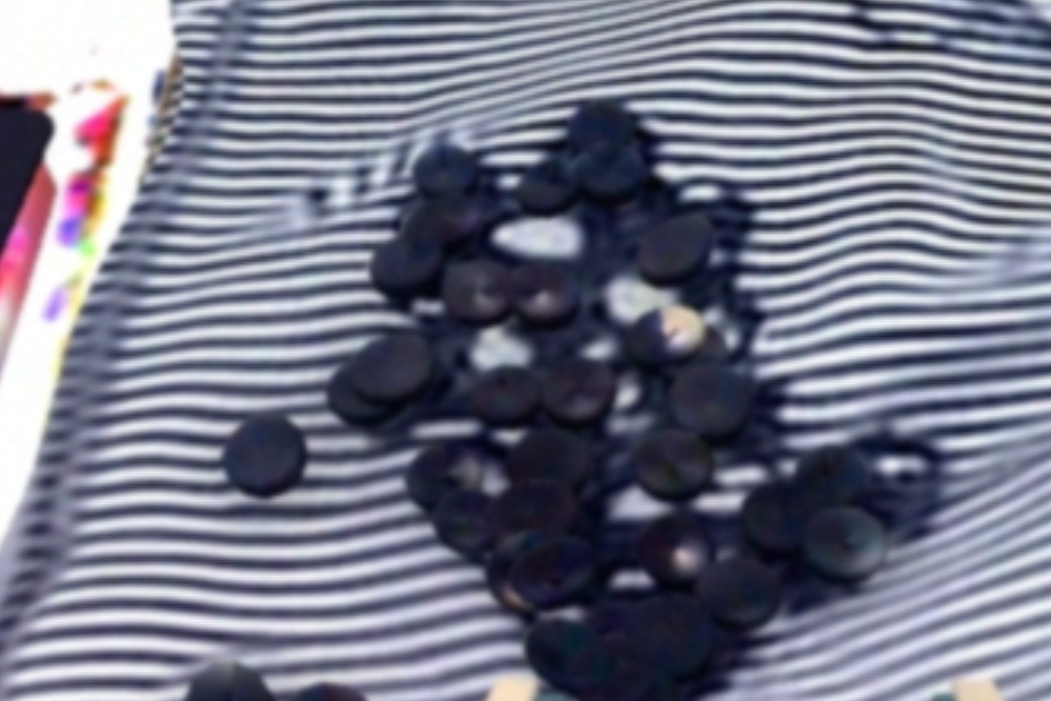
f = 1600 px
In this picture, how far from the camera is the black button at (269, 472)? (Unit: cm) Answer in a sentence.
It's 28.1 centimetres away.
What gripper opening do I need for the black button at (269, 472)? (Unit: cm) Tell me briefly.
The black button at (269, 472): about 1.5 centimetres.
